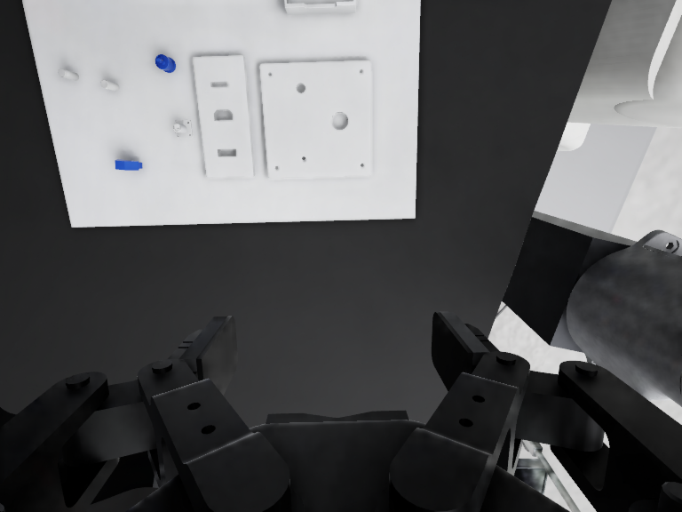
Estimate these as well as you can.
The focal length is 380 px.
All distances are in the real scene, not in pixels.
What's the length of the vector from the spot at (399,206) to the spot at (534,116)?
6.6in.
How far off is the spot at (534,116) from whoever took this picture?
15.5in.
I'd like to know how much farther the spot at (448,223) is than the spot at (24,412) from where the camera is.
13.5in.
